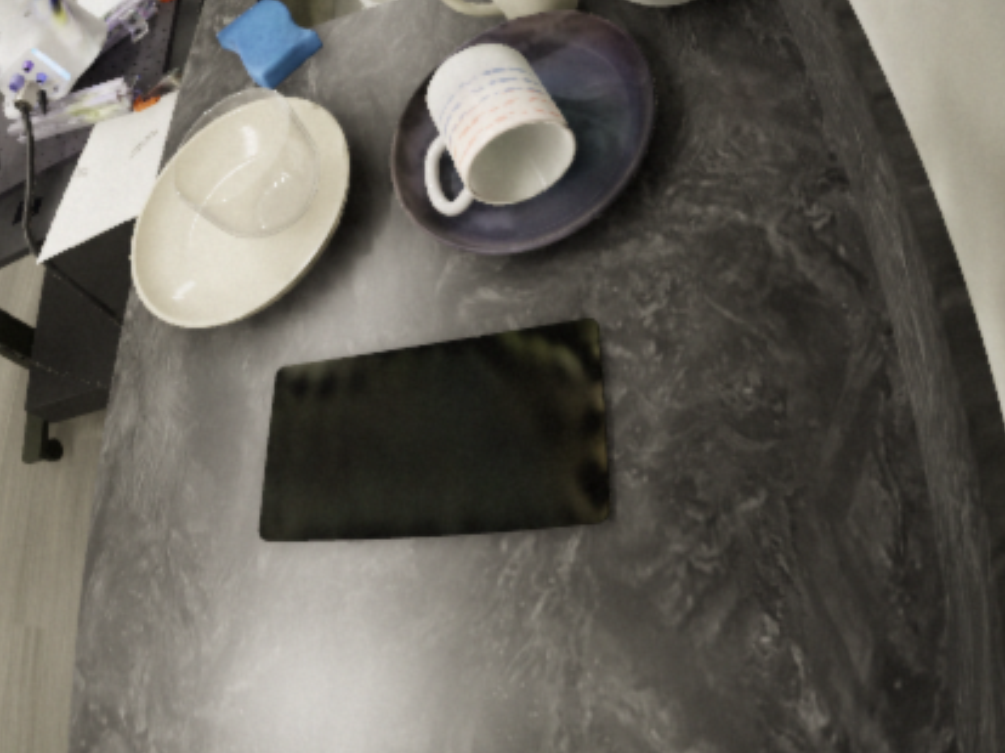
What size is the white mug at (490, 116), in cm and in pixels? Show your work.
Real size ≈ 11.4 cm
Opposite edges: (476, 46), (509, 203)
Apparent size = √((509 − 476)² + (203 − 46)²) = 160 px
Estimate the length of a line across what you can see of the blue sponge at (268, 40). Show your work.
Real size ≈ 6.8 cm
Opposite edges: (242, 63), (293, 20)
Apparent size = √((293 − 242)² + (63 − 20)²) = 67 px
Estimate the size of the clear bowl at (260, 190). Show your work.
Real size ≈ 10.4 cm
Opposite edges: (203, 215), (299, 119)
Apparent size = √((299 − 203)² + (215 − 119)²) = 136 px
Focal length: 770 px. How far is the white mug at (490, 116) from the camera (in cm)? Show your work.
Distance from the camera = focal length × real size ÷ apparent size = 770 × 11.4 ÷ 160 = 54.9 cm
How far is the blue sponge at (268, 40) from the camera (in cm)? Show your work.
Distance from the camera = focal length × real size ÷ apparent size = 770 × 6.8 ÷ 67 = 78.1 cm
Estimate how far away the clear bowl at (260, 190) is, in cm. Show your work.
Distance from the camera = focal length × real size ÷ apparent size = 770 × 10.4 ÷ 136 = 58.9 cm
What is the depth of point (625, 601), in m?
0.401
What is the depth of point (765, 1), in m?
0.554
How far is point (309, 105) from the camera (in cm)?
65.1
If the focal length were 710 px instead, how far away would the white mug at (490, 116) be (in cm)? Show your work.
Distance from the camera = focal length × real size ÷ apparent size = 710 × 11.4 ÷ 160 = 50.6 cm
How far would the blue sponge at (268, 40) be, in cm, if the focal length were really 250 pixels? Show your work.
Distance from the camera = focal length × real size ÷ apparent size = 250 × 6.8 ÷ 67 = 25.4 cm
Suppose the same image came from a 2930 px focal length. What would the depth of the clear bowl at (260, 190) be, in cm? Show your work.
Distance from the camera = focal length × real size ÷ apparent size = 2930 × 10.4 ÷ 136 = 224.1 cm
